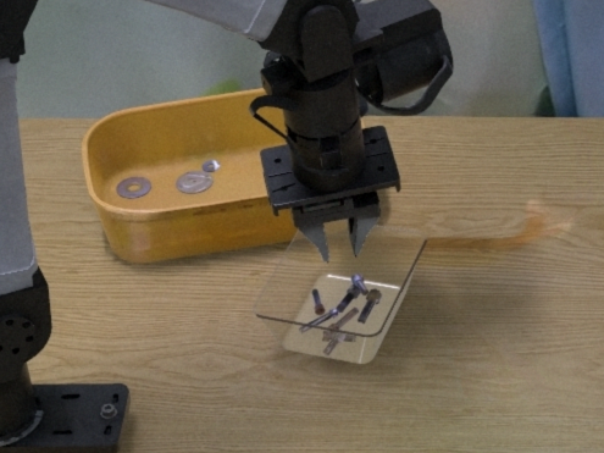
farther object (point (15, 153) | the purple-grey washer located at (142, 181)): purple-grey washer located at (142, 181)
point (127, 187) camera distance (centimeters): 175
point (57, 449) vs point (227, 108) nearer camera: point (57, 449)
